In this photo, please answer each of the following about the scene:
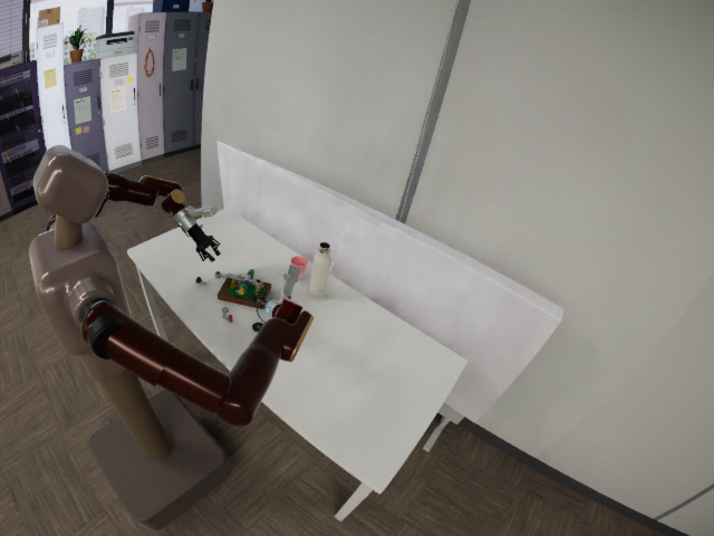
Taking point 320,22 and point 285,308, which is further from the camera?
point 320,22

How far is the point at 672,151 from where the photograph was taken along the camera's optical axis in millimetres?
688

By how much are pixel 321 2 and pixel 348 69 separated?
0.39 meters

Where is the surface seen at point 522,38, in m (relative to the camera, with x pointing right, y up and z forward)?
(0.565, 0.781, 0.844)

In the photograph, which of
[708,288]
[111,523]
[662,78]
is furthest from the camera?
[111,523]

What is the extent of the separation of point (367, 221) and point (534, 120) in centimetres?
72.9

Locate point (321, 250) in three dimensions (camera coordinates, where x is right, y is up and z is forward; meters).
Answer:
(-0.123, 0.060, 1.152)

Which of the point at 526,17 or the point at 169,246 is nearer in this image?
the point at 526,17

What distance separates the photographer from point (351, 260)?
137.6cm

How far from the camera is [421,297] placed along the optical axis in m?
1.26

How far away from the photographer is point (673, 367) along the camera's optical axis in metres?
0.89

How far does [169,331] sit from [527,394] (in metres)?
2.08

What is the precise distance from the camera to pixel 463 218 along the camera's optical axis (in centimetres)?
126.8

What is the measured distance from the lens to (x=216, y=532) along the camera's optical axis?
3.402 ft

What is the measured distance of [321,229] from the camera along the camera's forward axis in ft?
4.65

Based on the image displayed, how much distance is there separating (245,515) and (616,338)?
174.8 centimetres

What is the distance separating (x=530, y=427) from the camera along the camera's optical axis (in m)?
1.44
